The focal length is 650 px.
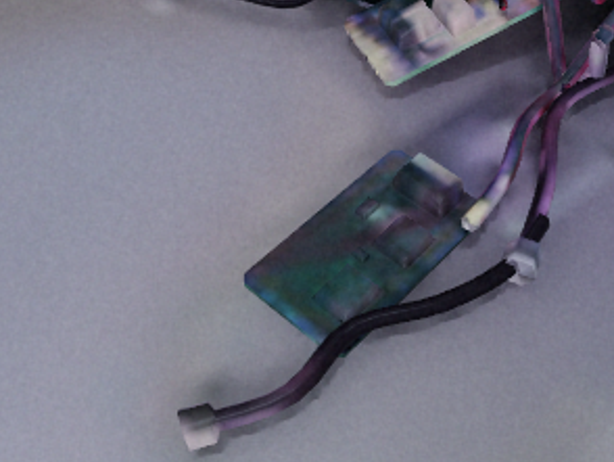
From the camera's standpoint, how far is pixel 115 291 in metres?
0.087

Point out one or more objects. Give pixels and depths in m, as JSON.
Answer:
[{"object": "green board", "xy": [379, 247], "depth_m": 0.087}]

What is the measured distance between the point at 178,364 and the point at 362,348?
2.3 centimetres

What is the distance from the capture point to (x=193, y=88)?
11.1cm

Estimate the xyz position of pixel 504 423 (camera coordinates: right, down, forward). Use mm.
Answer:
(24, 23, 74)

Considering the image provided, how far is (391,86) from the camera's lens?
4.36 inches

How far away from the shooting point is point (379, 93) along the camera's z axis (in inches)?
4.32

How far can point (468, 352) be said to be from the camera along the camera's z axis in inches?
3.14

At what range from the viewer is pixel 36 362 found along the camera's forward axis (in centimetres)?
8.1

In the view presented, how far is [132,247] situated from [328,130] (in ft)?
0.115

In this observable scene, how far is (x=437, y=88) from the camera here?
11.0 cm

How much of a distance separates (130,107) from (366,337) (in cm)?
5.4

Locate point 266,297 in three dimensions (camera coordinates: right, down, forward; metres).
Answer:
(-0.005, 0.009, 0.083)

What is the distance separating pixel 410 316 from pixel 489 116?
43mm

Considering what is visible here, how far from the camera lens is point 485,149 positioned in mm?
102
